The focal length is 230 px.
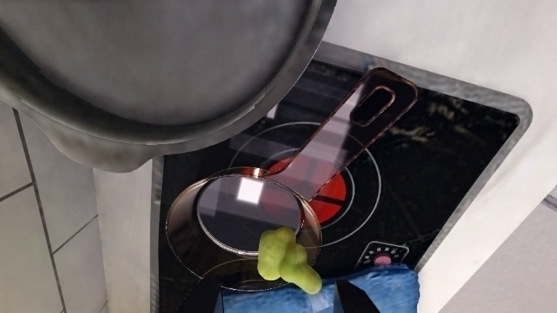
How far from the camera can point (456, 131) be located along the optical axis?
120 mm

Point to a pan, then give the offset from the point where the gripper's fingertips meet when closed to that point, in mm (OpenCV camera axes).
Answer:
[199, 237], offset (-52, -4, 56)

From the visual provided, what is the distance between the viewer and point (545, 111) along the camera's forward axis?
0.387ft

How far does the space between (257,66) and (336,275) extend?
17.3 centimetres

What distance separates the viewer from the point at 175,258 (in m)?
0.17

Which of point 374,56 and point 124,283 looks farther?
point 124,283

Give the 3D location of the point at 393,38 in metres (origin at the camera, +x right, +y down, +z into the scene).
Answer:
(0.054, -0.055, 0.106)

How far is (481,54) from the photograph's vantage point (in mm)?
107

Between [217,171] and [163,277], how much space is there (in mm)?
110

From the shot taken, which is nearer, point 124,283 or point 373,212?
point 373,212

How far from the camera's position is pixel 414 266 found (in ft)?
0.54

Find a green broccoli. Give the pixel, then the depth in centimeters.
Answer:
(275, 252), 13.1 centimeters

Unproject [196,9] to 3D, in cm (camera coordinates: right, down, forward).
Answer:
(-1.4, -2.5, 3.9)

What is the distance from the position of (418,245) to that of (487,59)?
0.12 meters

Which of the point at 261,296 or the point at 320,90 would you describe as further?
the point at 261,296

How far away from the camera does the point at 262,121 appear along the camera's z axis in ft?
0.40

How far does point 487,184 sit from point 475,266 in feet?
0.24

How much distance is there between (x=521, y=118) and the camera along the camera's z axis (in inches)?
4.54

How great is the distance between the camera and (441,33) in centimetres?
10.4
